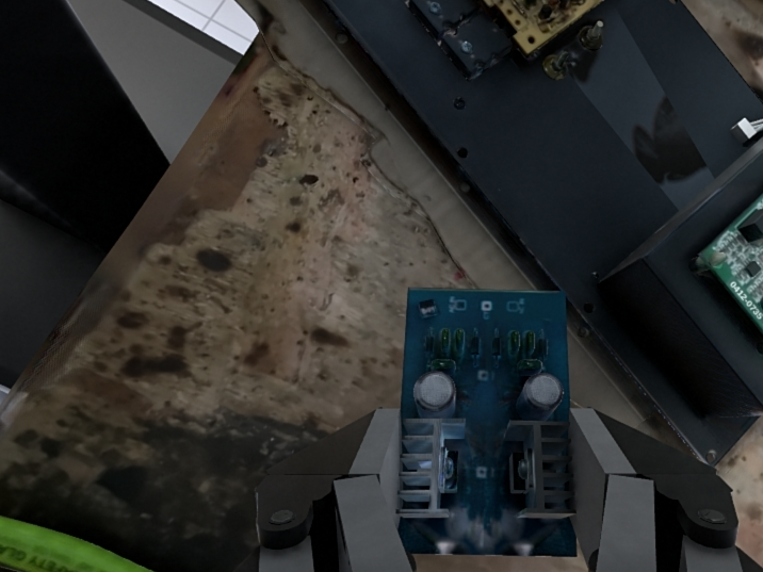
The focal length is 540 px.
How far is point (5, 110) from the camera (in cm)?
45.2
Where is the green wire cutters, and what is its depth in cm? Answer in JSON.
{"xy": [37, 545], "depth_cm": 18.2}
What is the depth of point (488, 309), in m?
0.173
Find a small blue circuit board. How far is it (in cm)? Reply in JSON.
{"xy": [476, 353], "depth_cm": 16.6}
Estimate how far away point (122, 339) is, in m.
0.211
